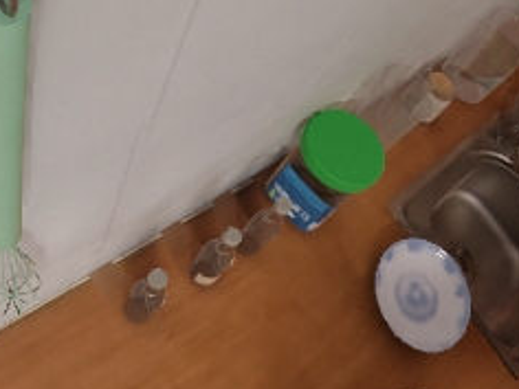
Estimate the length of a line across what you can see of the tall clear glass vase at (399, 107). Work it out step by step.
Physical size ≈ 9.5 cm
Edge pixels: (378, 81), (415, 127)
Size in pixels = √((415 - 378)² + (127 - 81)²) = 59 px
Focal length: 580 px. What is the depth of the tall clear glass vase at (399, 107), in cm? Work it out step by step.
Distance = focal length · physical size / size in pixels = 580 · 9.5 / 59 = 93.4 cm
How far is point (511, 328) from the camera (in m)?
1.113
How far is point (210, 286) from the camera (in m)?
0.876
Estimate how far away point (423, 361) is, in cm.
91.2
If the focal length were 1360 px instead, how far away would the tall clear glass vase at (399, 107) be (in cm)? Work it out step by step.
Distance = focal length · physical size / size in pixels = 1360 · 9.5 / 59 = 219.0 cm
